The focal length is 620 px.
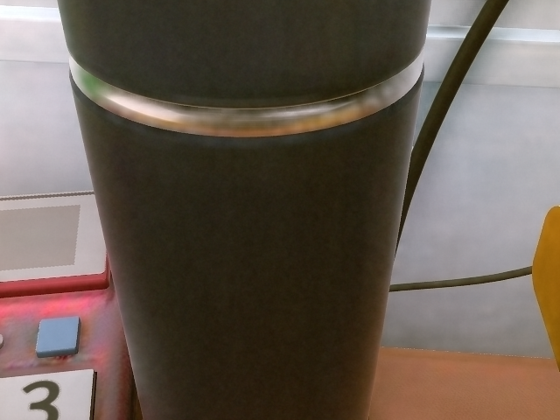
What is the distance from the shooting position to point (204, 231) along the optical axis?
103 mm

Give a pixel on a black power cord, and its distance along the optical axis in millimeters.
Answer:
(421, 143), 209 millimeters

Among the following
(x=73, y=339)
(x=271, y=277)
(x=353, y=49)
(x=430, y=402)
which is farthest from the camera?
(x=430, y=402)

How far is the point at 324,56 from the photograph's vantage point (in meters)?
0.087

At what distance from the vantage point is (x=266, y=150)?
0.304 ft

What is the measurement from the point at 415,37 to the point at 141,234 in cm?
5.7

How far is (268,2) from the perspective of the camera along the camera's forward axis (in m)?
0.080

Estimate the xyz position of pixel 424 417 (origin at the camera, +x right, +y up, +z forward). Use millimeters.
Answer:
(51, -74, 220)

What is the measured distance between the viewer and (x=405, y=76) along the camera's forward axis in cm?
10.2

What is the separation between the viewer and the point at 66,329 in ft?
0.594

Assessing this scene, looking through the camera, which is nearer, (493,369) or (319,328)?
(319,328)

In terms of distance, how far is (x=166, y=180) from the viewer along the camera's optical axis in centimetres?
9.9

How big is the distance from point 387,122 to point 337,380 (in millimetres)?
62

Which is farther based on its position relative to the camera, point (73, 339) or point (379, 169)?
point (73, 339)

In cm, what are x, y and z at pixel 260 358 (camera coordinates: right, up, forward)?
(-0.4, -2.9, 12.2)

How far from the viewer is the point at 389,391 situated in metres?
0.228

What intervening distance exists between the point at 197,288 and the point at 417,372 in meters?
0.149
